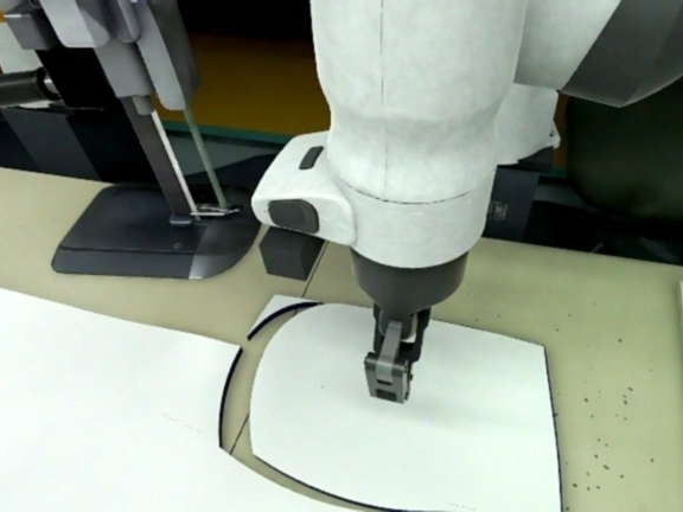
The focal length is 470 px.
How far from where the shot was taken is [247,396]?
456 millimetres

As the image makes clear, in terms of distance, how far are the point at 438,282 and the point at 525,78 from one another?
12.1 cm

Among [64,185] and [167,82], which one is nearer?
[167,82]

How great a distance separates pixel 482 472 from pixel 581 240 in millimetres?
1486

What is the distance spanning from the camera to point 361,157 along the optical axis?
0.692ft

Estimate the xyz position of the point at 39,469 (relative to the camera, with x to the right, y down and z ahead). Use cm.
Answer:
(-25.4, 18.1, 41.9)

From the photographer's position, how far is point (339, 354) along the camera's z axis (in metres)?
0.466

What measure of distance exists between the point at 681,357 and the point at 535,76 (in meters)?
0.362

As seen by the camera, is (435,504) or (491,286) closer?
(435,504)

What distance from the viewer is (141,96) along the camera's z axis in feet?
1.518

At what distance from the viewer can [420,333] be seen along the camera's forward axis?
319mm

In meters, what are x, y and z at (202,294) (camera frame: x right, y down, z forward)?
(-0.157, 0.044, 0.550)

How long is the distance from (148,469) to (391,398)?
22.8cm

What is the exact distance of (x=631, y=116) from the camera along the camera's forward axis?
1.434m

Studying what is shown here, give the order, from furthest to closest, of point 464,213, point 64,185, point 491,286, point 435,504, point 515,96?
point 64,185 > point 515,96 > point 491,286 > point 435,504 > point 464,213

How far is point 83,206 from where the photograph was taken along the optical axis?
67.9cm

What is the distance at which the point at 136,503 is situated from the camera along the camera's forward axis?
1.283ft
